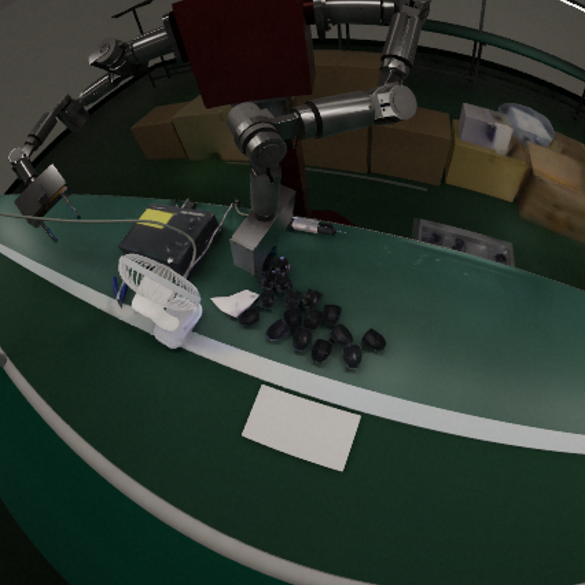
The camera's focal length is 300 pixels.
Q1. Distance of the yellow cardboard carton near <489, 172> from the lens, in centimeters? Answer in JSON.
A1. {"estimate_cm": 152.6}

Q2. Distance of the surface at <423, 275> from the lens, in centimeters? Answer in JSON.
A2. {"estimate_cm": 58.7}

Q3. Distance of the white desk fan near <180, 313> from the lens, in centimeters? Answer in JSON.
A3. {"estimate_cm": 60.7}

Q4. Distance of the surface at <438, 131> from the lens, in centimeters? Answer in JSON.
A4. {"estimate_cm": 148.5}

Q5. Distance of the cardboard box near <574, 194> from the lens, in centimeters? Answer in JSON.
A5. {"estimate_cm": 115.2}

